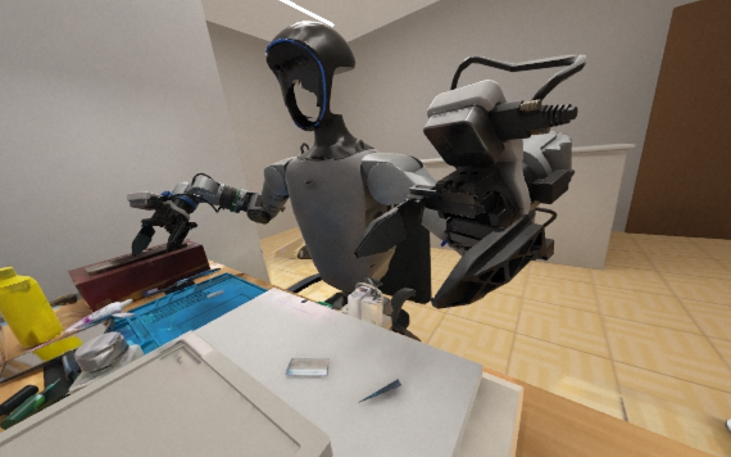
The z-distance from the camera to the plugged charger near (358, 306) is 408 mm.
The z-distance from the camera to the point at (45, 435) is 169 mm.
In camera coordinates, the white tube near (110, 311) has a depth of 568 mm.
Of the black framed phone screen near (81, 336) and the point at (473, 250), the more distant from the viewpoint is the black framed phone screen near (81, 336).
